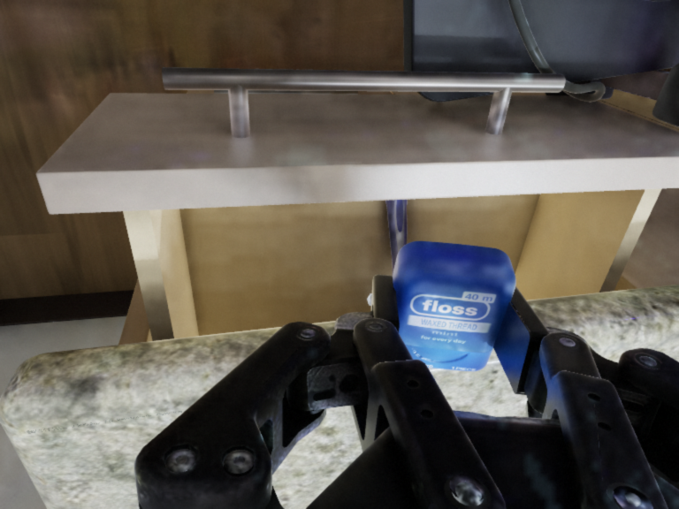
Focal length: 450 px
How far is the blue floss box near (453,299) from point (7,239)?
1162 mm
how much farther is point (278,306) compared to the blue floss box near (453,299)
232 mm
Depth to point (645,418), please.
114 mm
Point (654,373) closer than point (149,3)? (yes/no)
Yes
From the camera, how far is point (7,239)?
1008 mm
